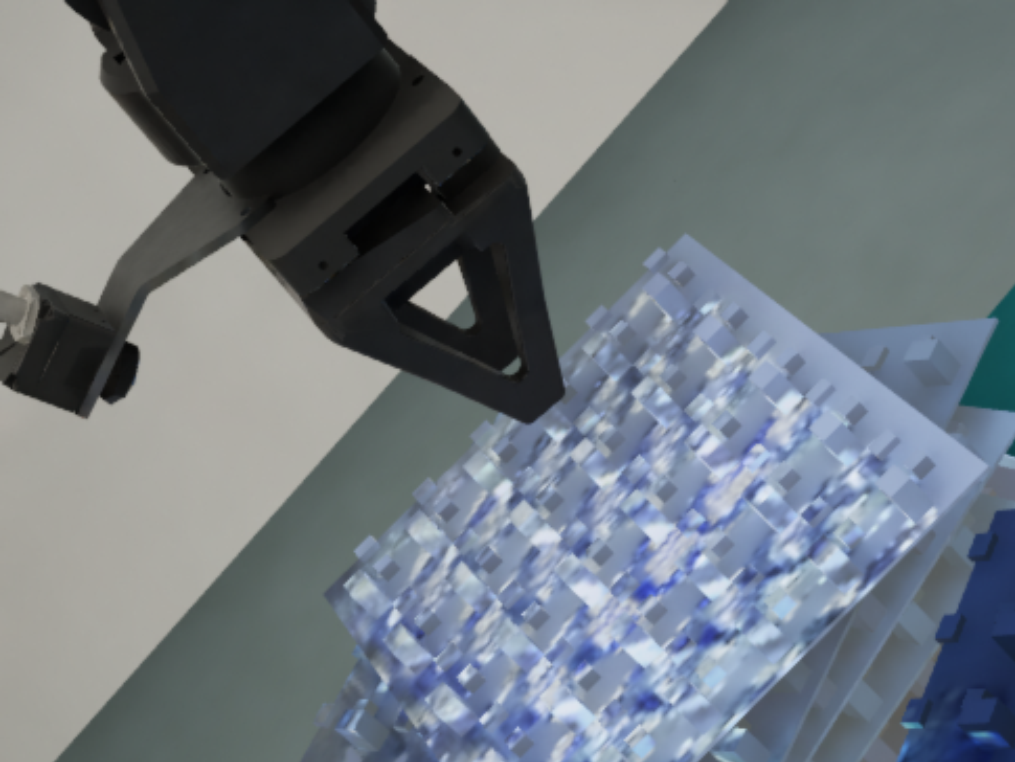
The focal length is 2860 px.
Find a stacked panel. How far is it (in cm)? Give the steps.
Location: (540, 626)
Endpoints: (431, 751), (834, 347)
Span in pixels = sqrt((834 - 431)**2 + (751 - 347)**2) = 571 px
Real span ~ 15.4 cm
Depth = focal length * real span / span in pixels = 2860 * 15.4 / 571 = 77.1 cm
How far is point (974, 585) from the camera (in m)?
0.696
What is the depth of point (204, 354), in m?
2.607
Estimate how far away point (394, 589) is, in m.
0.836
